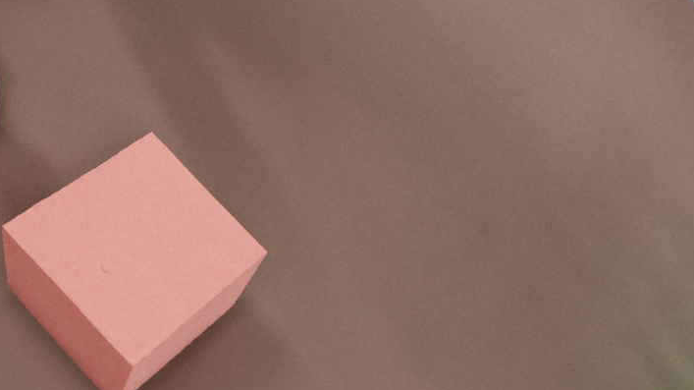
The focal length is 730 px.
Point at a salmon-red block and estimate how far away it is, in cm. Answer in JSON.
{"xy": [121, 291], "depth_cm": 23.5}
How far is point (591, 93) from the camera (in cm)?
47.1
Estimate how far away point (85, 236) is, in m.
0.24
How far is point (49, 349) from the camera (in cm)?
27.4
